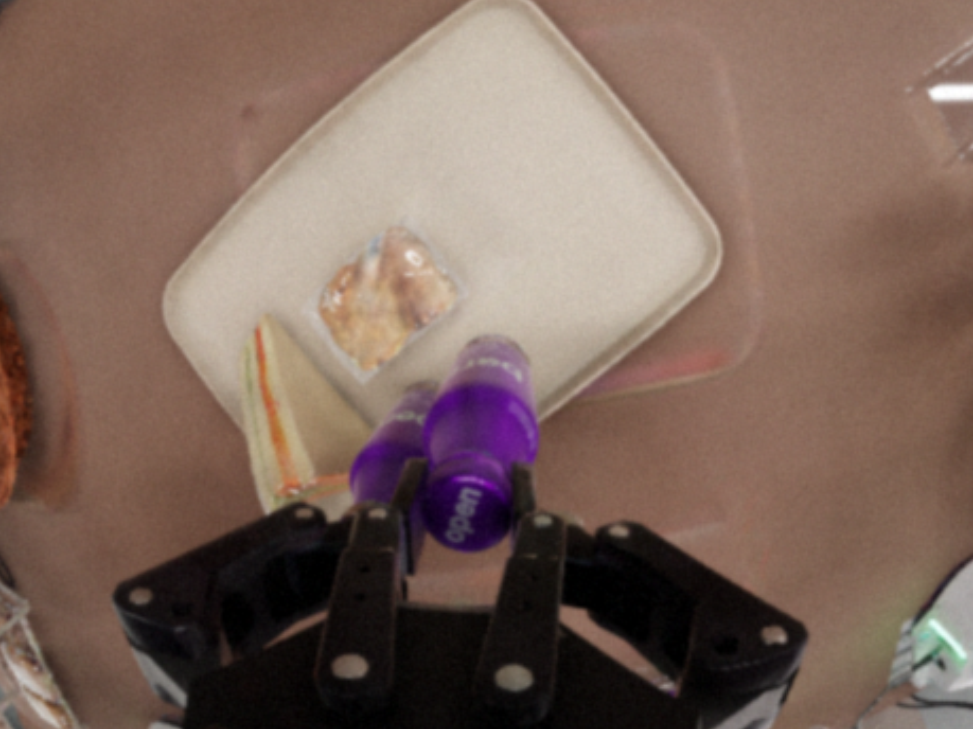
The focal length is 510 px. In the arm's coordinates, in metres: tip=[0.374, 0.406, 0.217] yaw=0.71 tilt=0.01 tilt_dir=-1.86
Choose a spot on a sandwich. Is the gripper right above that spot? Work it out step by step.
Sandwich: at (297, 420)
Spot straight below the gripper: (488, 388)
Gap right in the picture ≈ -0.118 m
Gap up in the picture ≈ -0.027 m
Picture right, in the arm's axes = (cos(yaw), sin(yaw)) = (cos(0.71), sin(0.71)) = (0.758, 0.652)
Picture up, in the arm's axes = (-sin(yaw), cos(yaw)) = (-0.652, 0.758)
Move = gap right * picture right + gap up * picture up = -0.118 * (0.758, 0.652) + (-0.027) * (-0.652, 0.758) = (-0.072, -0.097) m
Target = tip + move = (0.374, 0.406) + (-0.072, -0.097) = (0.302, 0.309) m
Distance to move = sqrt((-0.072)^2 + (-0.097)^2) = 0.121 m
Lined up (within 0.02 m)? 0.121 >= 0.02, so no
